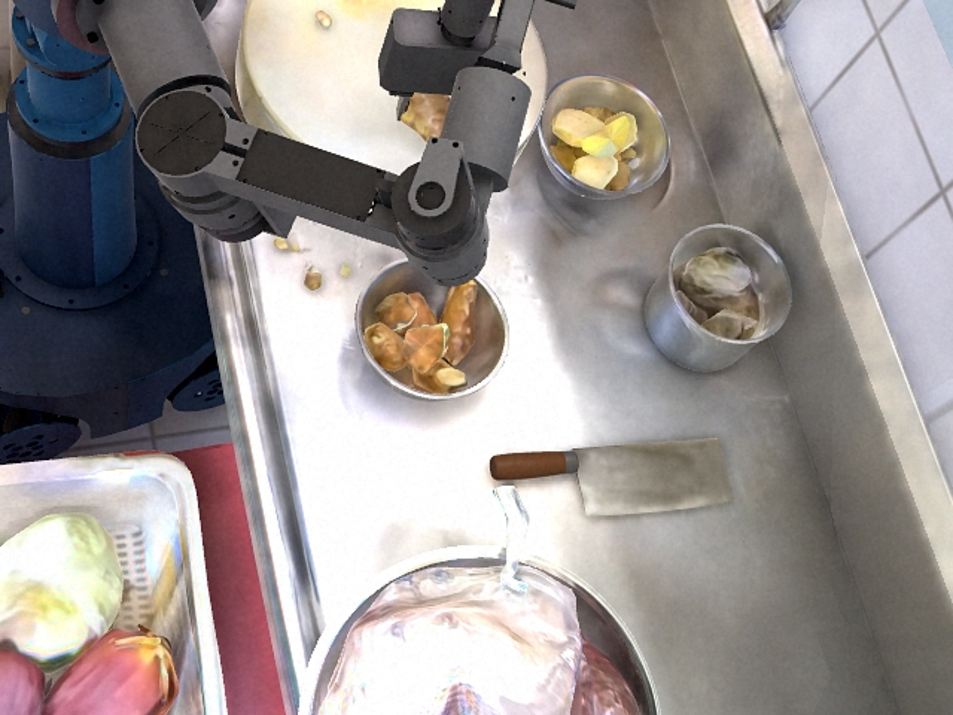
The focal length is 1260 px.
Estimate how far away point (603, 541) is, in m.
1.437
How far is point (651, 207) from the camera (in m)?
1.637
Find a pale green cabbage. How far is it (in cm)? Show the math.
Location: (43, 611)
Edge pixels: (61, 514), (61, 668)
Apparent size = 668 − 514 = 154 px
Real size ≈ 17.2 cm
Depth = focal length × real size / apparent size = 1260 × 17.2 / 154 = 140.7 cm
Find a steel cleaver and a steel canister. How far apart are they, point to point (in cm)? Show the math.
Steel cleaver: pixel (700, 481), depth ≈ 149.4 cm
Steel canister: pixel (688, 334), depth ≈ 148.5 cm
Offset in the image plane ≈ 17.5 cm
Depth offset = 149.4 − 148.5 = 0.9 cm
Straight-line distance = √(offset in the image plane² + depth offset²) = √(17.5² + 0.9²) = 17.5 cm
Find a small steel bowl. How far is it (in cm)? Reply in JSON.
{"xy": [608, 90], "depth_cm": 162.3}
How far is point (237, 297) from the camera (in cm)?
140.7
